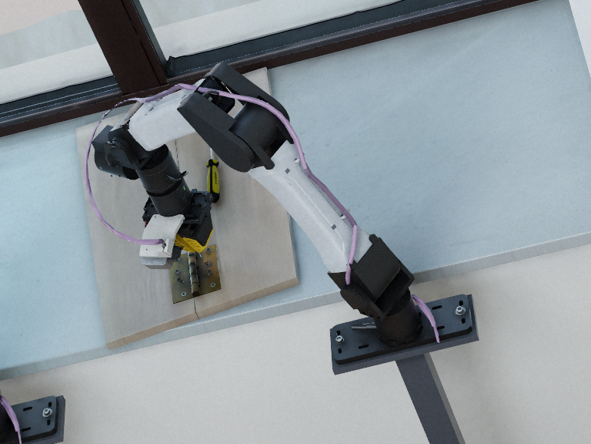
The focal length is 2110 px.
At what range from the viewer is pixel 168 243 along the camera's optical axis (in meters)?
3.033

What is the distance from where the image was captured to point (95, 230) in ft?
10.927

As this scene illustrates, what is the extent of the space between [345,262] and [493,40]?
67.8 centimetres

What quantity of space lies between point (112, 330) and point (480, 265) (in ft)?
1.834

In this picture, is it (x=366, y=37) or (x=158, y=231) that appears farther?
(x=366, y=37)

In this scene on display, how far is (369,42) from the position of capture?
3.476 meters

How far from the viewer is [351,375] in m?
3.244

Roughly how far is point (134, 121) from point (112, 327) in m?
0.371

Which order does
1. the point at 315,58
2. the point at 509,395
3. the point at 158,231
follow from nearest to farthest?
the point at 158,231 < the point at 509,395 < the point at 315,58

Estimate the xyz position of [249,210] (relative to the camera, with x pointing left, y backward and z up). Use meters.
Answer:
(0.071, -3.249, 0.017)

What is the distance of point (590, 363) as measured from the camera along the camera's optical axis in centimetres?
322.9

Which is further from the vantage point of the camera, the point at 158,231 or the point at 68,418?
the point at 68,418

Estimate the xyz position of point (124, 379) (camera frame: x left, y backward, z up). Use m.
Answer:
(0.264, -3.249, -0.243)

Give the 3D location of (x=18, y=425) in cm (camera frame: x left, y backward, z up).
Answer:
(40.0, -304.1, -29.2)

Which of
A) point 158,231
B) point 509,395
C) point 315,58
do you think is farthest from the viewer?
point 315,58

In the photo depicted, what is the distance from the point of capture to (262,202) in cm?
325.4

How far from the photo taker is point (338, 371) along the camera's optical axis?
9.719ft

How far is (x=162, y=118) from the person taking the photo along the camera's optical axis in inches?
113.83

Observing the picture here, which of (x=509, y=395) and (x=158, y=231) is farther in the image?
(x=509, y=395)

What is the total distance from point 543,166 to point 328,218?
0.446 m

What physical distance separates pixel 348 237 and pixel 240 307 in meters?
0.326

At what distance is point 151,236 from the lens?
121.12 inches

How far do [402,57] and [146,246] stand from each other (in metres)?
0.606
